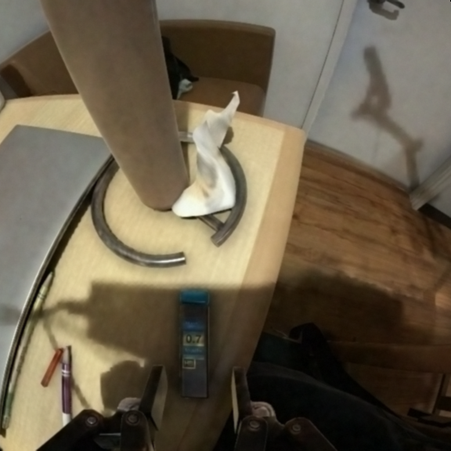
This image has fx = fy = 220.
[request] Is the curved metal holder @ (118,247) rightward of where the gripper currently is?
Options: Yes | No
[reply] No
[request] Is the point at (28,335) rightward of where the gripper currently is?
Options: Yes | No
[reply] No
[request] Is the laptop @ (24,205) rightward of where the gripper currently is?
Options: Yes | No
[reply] No
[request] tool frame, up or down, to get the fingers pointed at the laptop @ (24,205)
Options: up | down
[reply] up
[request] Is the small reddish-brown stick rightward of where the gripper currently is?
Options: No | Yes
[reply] No
